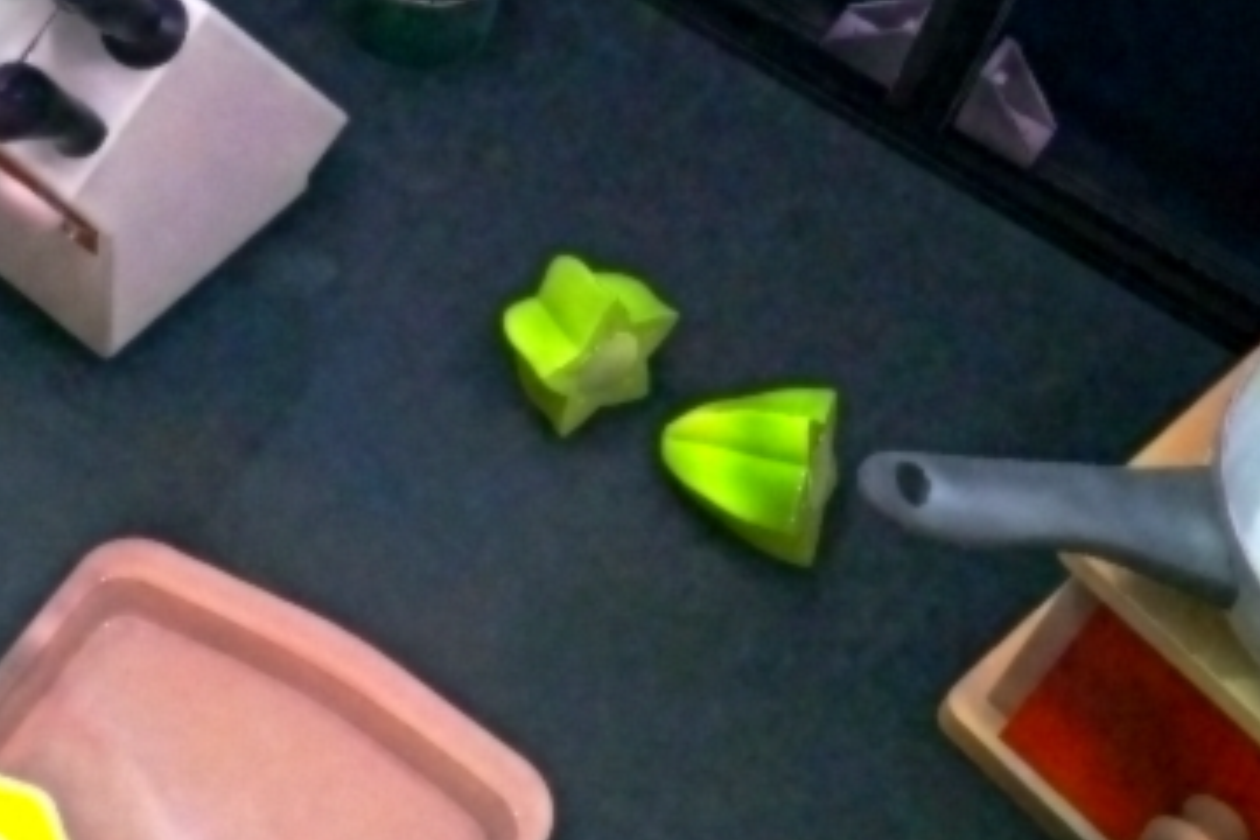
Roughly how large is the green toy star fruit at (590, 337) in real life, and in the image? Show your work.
Physical span ≈ 4.7 cm
Opposite edges: (532, 400), (640, 284)
Span in pixels = √((640 - 532)² + (400 - 284)²) = 158 px
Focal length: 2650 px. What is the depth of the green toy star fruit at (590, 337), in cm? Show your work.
Depth = focal length · physical span / span in pixels = 2650 · 4.7 / 158 = 78.8 cm
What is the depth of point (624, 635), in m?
0.75
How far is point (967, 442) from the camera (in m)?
0.81
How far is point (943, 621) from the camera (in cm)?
76.9
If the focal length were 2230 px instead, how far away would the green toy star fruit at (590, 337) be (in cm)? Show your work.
Depth = focal length · physical span / span in pixels = 2230 · 4.7 / 158 = 66.3 cm
